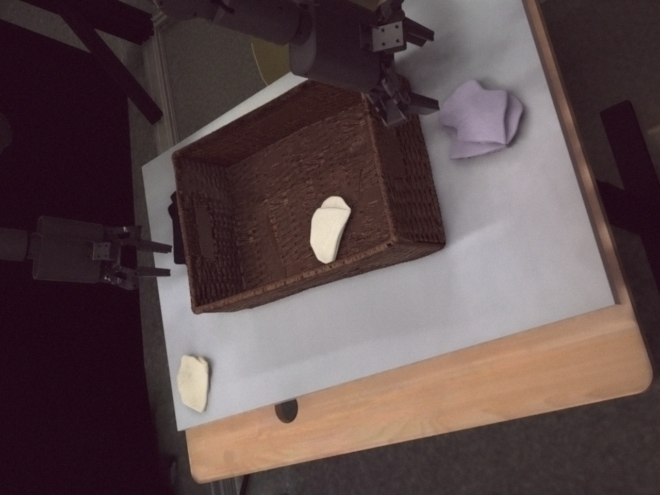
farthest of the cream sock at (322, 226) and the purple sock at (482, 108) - The cream sock
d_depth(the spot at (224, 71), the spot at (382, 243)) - 4.4 ft
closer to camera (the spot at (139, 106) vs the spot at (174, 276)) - The spot at (174, 276)
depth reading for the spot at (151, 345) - 7.6 ft
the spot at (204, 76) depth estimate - 7.5 ft
